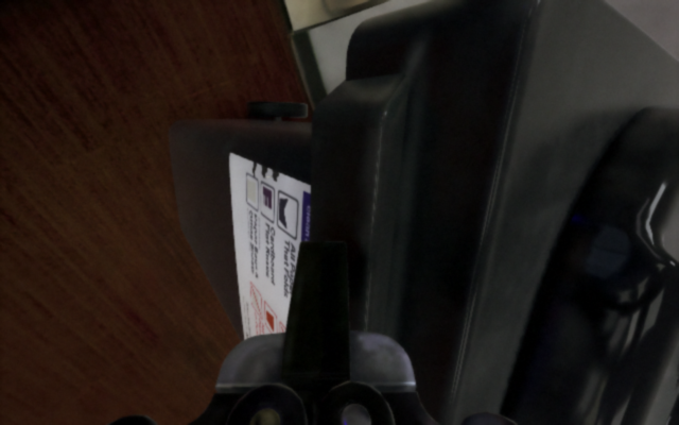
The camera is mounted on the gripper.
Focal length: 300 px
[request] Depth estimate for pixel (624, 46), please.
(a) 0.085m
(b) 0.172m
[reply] a
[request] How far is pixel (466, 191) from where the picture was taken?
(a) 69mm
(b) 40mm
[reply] a
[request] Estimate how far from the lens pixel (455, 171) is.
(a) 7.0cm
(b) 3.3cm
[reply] a
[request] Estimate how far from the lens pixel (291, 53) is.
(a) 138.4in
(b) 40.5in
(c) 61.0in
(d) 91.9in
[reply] b
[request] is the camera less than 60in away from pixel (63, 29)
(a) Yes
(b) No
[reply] a
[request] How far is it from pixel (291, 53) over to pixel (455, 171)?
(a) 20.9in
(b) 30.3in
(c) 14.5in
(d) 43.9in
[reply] d
